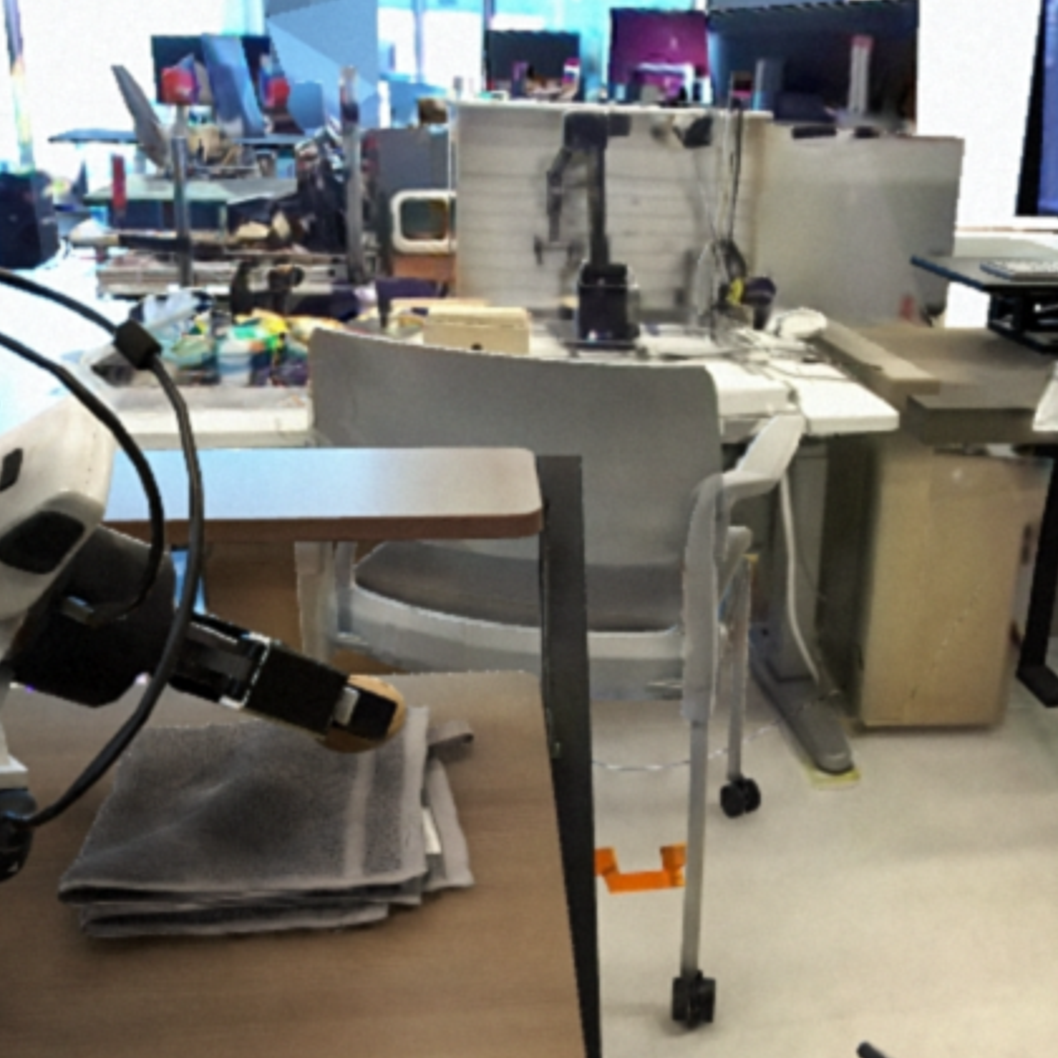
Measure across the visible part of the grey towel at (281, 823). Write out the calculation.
Physical size ≈ 18.0 cm
Edge pixels: (86, 839), (455, 810)
Size in the image = √((455 − 86)² + (839 − 810)²) = 370 px
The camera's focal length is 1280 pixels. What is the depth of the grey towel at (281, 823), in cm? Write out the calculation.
Distance = focal length × physical size ÷ size in the image = 1280 × 18.0 ÷ 370 = 62.3 cm
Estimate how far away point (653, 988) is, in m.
1.599
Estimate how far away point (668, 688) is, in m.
1.479
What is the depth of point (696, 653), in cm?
142.8
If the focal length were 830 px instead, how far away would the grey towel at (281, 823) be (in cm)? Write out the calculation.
Distance = focal length × physical size ÷ size in the image = 830 × 18.0 ÷ 370 = 40.4 cm
